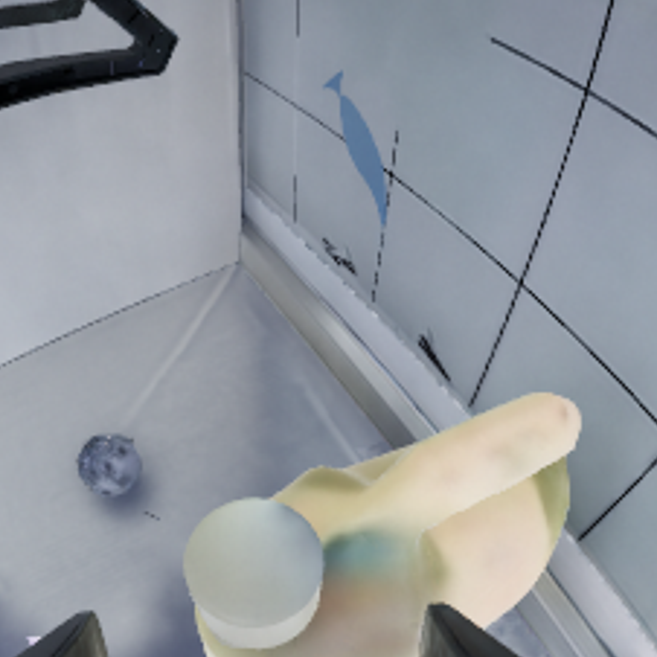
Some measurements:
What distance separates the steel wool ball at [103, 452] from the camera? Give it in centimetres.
36.6 centimetres
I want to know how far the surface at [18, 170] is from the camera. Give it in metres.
0.357 metres
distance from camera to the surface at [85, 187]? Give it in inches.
15.8 inches
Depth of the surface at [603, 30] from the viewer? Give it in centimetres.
17.7 centimetres
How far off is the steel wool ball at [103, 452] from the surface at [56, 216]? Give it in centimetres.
17.9 centimetres
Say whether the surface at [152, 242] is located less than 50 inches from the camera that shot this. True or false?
True
